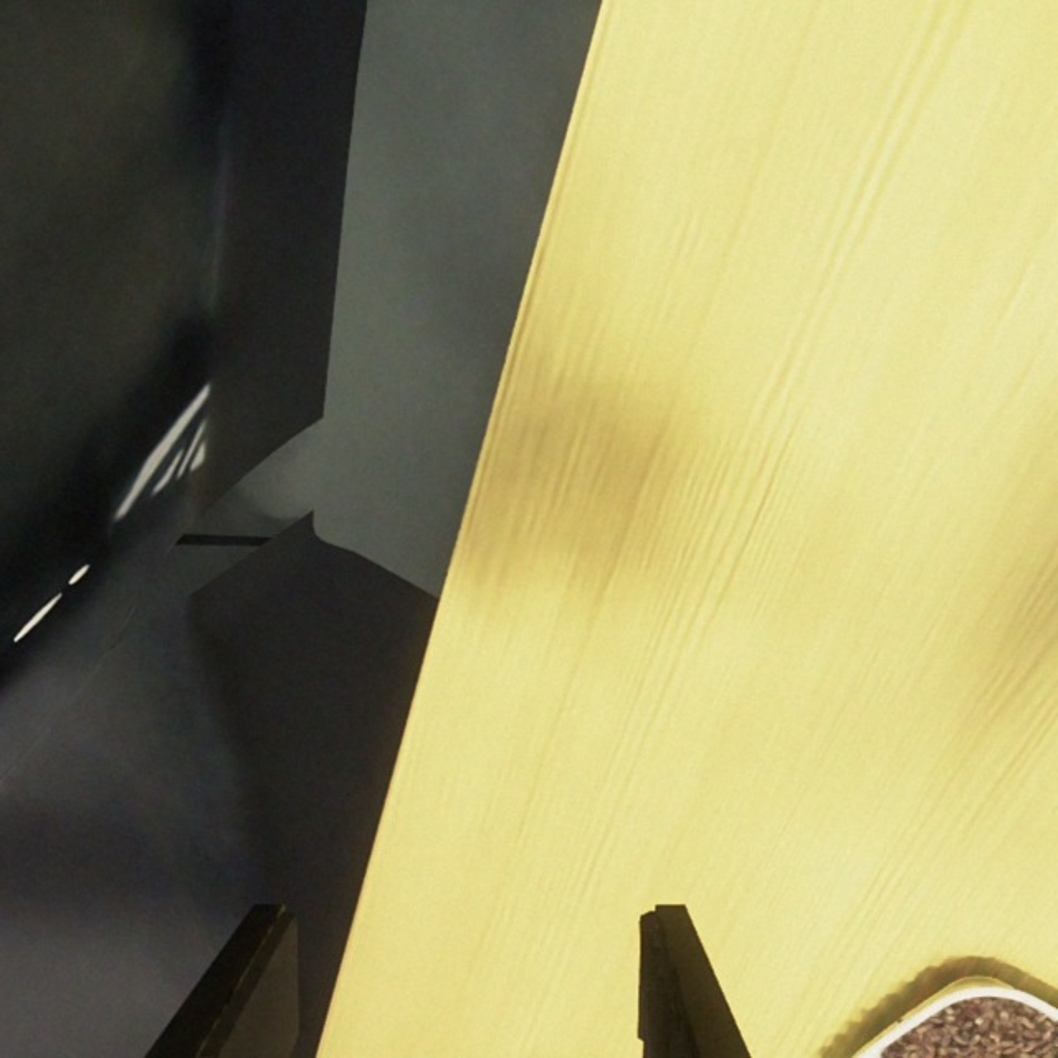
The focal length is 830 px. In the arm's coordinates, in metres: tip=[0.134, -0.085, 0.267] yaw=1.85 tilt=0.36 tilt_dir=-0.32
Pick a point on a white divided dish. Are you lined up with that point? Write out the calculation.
White divided dish: pixel (891, 1032)
Where the gripper would land: (601, 574)
Gap right in the image ≈ 0.152 m
Gap up in the image ≈ -0.218 m
Image right, in the arm's axes = (cos(yaw), sin(yaw)) = (cos(1.85), sin(1.85)) = (-0.276, 0.961)
Image up, in the arm's axes = (-sin(yaw), cos(yaw)) = (-0.961, -0.276)
Move = gap right * image right + gap up * image up = 0.152 * (-0.276, 0.961) + (-0.218) * (-0.961, -0.276) = (0.168, 0.206) m
Goal = tip + move = (0.134, -0.085) + (0.168, 0.206) = (0.302, 0.121) m
Distance to move = sqrt(0.168^2 + 0.206^2) = 0.266 m
Lined up (within 0.02 m)? 0.266 >= 0.02, so no
